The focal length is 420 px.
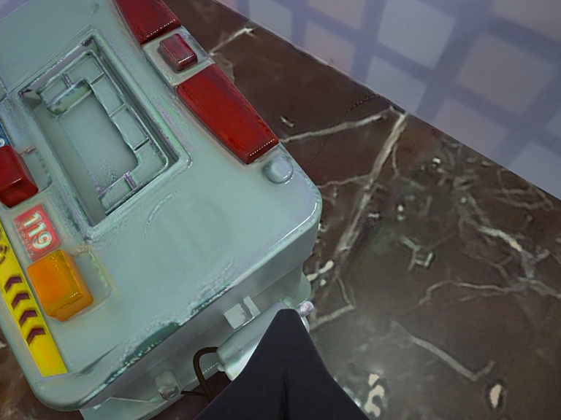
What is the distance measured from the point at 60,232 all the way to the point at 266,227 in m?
0.10

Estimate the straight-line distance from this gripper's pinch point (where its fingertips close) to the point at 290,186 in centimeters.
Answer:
9.3

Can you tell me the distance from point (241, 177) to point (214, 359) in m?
0.16

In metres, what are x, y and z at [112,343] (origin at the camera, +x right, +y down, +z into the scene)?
(-0.074, 0.058, 0.184)

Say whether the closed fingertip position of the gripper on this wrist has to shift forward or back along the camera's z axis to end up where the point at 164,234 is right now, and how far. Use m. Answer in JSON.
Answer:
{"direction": "forward", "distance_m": 0.086}

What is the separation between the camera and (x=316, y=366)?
0.245 ft

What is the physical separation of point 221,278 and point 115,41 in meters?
0.15

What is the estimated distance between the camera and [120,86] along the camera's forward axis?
237mm

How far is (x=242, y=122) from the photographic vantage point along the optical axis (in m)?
0.20

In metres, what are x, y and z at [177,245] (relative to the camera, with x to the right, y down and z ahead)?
(-0.047, 0.016, 0.193)

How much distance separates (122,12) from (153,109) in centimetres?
6.8

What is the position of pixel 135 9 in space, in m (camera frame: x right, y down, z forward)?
(-0.081, -0.111, 0.234)

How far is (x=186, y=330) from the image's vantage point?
193mm

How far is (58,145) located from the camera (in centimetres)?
24.2

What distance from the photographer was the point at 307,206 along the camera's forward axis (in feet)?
0.62

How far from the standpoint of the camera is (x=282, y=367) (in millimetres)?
74

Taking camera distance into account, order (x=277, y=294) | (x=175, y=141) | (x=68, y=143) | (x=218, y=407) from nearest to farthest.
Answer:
(x=218, y=407) → (x=175, y=141) → (x=68, y=143) → (x=277, y=294)

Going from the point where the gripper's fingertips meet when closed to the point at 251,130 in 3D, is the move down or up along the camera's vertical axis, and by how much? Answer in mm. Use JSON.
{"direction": "up", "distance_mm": 68}

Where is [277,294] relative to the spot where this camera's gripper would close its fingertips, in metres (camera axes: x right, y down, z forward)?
(-0.003, 0.024, 0.162)

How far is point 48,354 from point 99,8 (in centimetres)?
19.5

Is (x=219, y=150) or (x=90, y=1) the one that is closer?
(x=219, y=150)

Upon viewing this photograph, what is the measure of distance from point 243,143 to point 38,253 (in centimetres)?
11.3

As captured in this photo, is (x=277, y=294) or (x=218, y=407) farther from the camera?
(x=277, y=294)

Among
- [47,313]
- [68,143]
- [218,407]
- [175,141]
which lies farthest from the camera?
[68,143]

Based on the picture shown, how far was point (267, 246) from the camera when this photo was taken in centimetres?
18.6

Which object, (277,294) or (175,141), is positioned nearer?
(175,141)

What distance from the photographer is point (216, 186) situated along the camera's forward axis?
198mm
